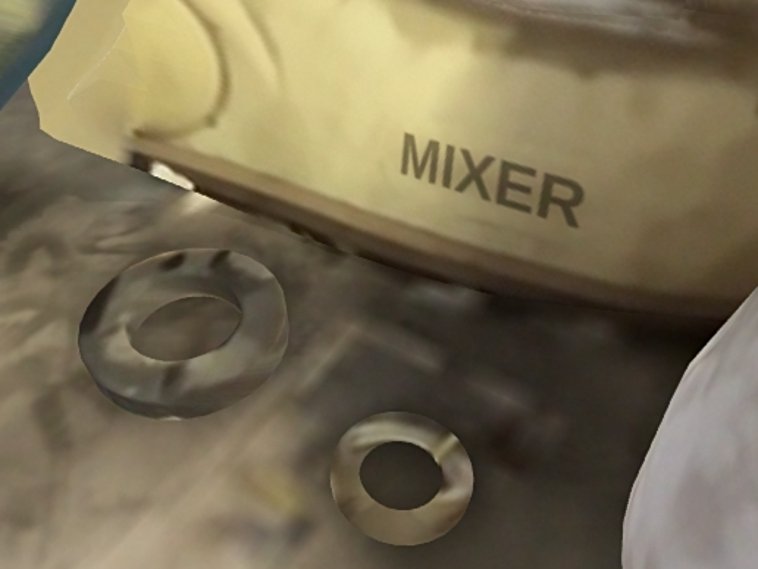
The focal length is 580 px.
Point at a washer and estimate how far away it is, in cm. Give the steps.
Pixel: (406, 427)
Edges: (330, 478), (472, 478)
Apparent span = 472 − 330 = 142 px
True span ≈ 3.3 cm
Depth = focal length × true span ÷ apparent span = 580 × 3.3 ÷ 142 = 13.5 cm
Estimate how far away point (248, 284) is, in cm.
17.6
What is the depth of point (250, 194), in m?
0.202
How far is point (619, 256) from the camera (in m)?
0.158
